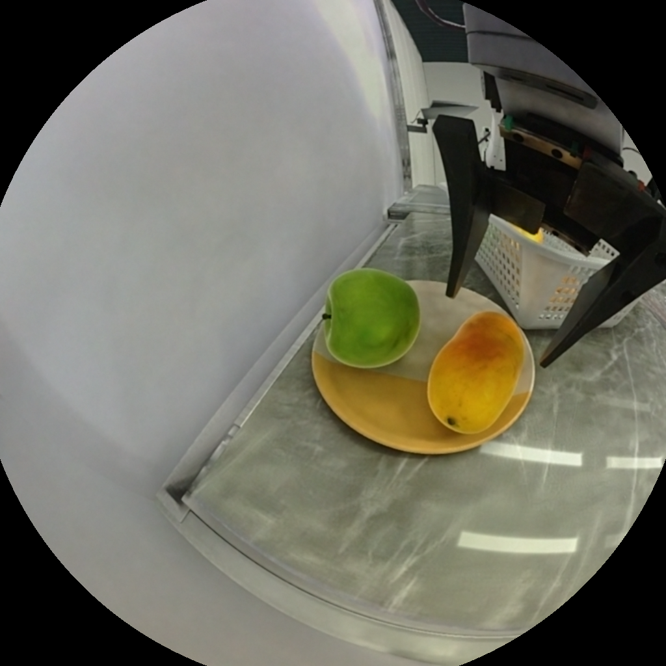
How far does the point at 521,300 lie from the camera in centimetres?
19.5

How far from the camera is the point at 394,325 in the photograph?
159mm

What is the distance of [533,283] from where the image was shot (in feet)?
0.55

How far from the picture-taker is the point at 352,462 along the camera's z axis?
154mm

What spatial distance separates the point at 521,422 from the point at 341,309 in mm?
168

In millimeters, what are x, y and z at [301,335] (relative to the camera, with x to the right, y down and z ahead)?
(-37, 3, 284)

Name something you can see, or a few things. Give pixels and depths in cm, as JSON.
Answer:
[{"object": "orange yellow mango", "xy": [458, 397], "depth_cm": 12.1}, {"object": "green apple", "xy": [380, 327], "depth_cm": 15.7}]

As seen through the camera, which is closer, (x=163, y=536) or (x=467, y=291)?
(x=163, y=536)

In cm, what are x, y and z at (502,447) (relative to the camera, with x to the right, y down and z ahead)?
(12.3, 8.3, 13.5)

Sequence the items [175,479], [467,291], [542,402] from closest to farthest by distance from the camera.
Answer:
1. [542,402]
2. [175,479]
3. [467,291]

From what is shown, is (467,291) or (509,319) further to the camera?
(467,291)

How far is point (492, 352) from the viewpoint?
13.0 cm

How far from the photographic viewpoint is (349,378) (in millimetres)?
202

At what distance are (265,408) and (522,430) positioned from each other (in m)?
0.21

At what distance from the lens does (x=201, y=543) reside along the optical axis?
132 mm

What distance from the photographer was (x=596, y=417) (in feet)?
0.39

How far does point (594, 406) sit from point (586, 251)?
0.473 ft

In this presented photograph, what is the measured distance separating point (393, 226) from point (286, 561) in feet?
2.01
